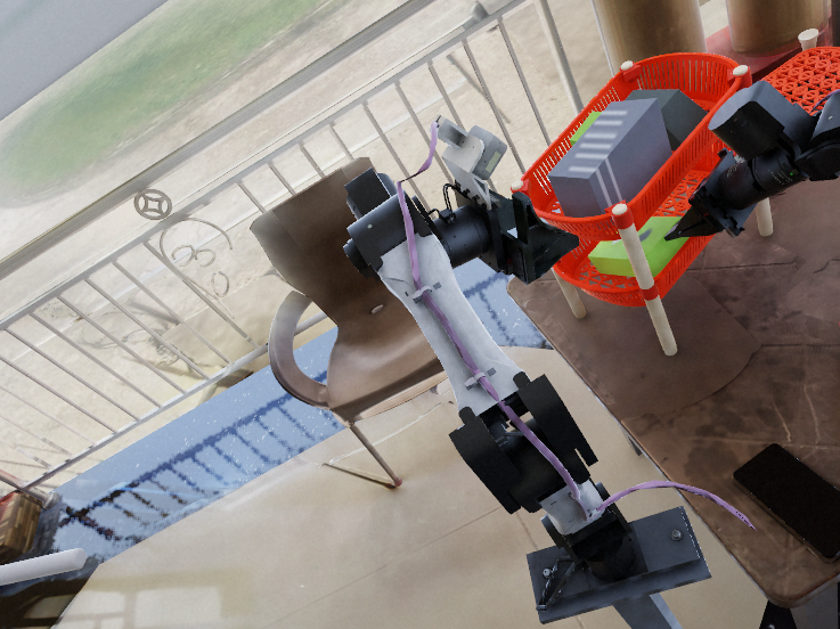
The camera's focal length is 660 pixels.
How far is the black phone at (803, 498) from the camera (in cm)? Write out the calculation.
Actual span ≈ 7.4 cm
Opposite edges: (784, 521), (822, 477)
Span in pixels = sqrt((822 - 784)^2 + (521 - 477)^2) = 58 px
Depth = focal length * actual span / span in pixels = 660 * 7.4 / 58 = 84.2 cm
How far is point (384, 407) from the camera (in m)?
1.712
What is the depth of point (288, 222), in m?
1.794
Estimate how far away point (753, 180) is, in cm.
79.8
